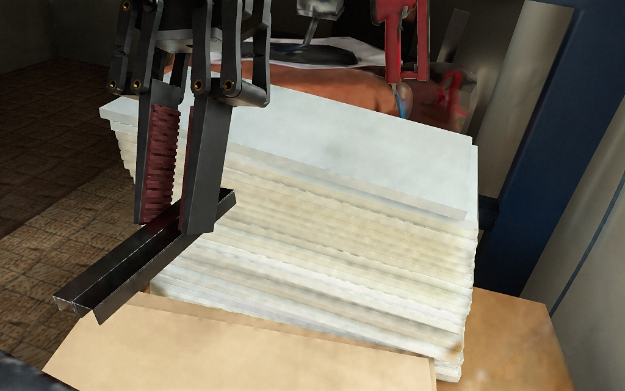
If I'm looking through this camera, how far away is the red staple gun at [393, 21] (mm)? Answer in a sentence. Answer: In camera coordinates, the red staple gun at [393, 21] has a depth of 918 mm.
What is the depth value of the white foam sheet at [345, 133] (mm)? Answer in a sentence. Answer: The z-distance from the camera to the white foam sheet at [345, 133] is 583 mm.
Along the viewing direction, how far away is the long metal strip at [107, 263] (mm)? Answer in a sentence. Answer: The long metal strip at [107, 263] has a depth from the camera of 230 mm.
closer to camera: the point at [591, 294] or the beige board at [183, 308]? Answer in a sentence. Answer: Comparing how far the point at [591, 294] and the beige board at [183, 308] are from the camera, the nearer is the beige board at [183, 308].
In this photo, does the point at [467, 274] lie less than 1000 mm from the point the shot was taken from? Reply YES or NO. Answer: YES
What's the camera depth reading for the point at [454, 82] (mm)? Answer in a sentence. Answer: The image puts the point at [454, 82] at a depth of 1422 mm.
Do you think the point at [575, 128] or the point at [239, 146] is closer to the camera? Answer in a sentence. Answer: Looking at the point at [575, 128] and the point at [239, 146], the camera sits closer to the point at [239, 146].
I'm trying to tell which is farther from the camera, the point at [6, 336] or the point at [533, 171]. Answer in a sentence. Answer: Of the pair the point at [6, 336] and the point at [533, 171], the one farther out is the point at [6, 336].
